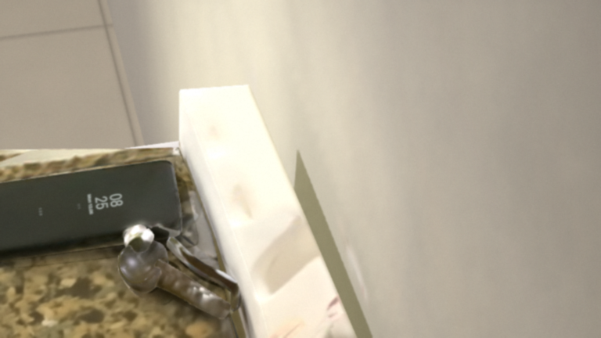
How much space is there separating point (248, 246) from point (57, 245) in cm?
15.8

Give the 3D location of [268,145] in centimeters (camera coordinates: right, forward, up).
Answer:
(-2.7, 126.4, 1.9)

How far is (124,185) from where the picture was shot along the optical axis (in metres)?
1.275

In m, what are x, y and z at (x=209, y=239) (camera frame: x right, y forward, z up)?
(-0.074, 1.258, -0.058)

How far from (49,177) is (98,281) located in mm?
113

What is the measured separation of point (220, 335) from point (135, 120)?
4.323 feet

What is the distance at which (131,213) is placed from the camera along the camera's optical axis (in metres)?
1.250

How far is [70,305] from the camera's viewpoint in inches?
47.29

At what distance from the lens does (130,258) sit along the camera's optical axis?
122.0 cm

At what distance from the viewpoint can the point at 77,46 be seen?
8.503ft

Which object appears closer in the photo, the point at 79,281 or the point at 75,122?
the point at 79,281

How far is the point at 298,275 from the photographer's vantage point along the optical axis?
1.168 meters

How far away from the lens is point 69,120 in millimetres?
2465

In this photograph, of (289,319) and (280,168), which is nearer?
(289,319)

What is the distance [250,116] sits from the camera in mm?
1287

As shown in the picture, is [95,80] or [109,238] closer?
[109,238]

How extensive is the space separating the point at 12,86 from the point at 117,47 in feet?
0.639
